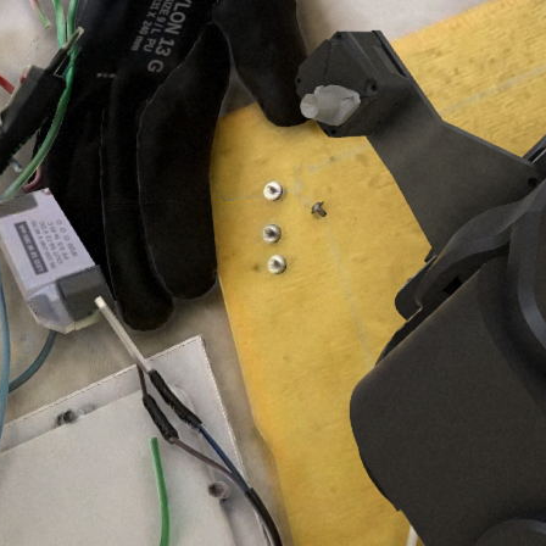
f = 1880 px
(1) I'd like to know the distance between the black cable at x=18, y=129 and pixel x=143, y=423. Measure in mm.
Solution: Approximately 134 millimetres.
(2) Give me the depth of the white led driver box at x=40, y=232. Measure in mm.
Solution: Somewhere near 763 millimetres.
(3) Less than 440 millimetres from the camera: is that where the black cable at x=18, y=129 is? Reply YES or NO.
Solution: NO.
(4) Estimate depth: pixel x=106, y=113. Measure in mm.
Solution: That's 777 millimetres.
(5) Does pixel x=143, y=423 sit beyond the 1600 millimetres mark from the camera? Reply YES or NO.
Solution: NO.
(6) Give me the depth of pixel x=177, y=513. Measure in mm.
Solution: 731 millimetres.
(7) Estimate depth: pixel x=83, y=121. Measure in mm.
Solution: Estimated at 782 millimetres.
